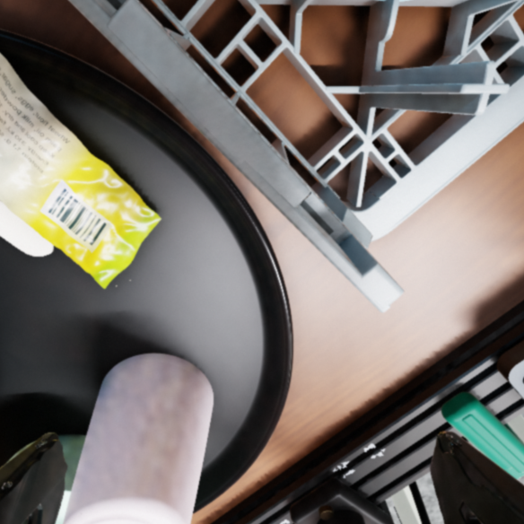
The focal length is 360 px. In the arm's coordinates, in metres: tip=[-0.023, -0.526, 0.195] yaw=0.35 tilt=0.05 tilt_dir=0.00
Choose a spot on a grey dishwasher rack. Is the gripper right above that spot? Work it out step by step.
Grey dishwasher rack: pixel (335, 227)
Spot straight below the gripper: (234, 245)
Offset right in the image ~ 0.035 m
Offset up in the image ~ 0.037 m
Image right, in the arm's axes = (cos(yaw), sin(yaw)) = (cos(0.35), sin(0.35)) = (0.939, 0.343)
Image up, in the arm's axes = (-sin(yaw), cos(yaw)) = (-0.343, 0.939)
Move = offset right * image right + offset up * image up = 0.035 * (0.939, 0.343) + 0.037 * (-0.343, 0.939) = (0.020, 0.047) m
Goal = tip + move = (-0.023, -0.526) + (0.020, 0.047) = (-0.003, -0.479) m
Length of the move = sqrt(0.020**2 + 0.047**2) = 0.051 m
Lined up (within 0.02 m)? 0.051 >= 0.02, so no
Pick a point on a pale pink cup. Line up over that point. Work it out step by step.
Pale pink cup: pixel (149, 474)
Spot straight below the gripper: (234, 245)
Offset right in the image ~ -0.041 m
Offset up in the image ~ -0.082 m
Image right, in the arm's axes = (cos(yaw), sin(yaw)) = (cos(0.35), sin(0.35)) = (0.939, 0.343)
Image up, in the arm's axes = (-sin(yaw), cos(yaw)) = (-0.343, 0.939)
Move = offset right * image right + offset up * image up = -0.041 * (0.939, 0.343) + (-0.082) * (-0.343, 0.939) = (-0.010, -0.091) m
Goal = tip + move = (-0.023, -0.526) + (-0.010, -0.091) = (-0.033, -0.617) m
Length of the move = sqrt((-0.010)**2 + (-0.091)**2) = 0.092 m
Lined up before the move (within 0.02 m)? 0.092 >= 0.02, so no
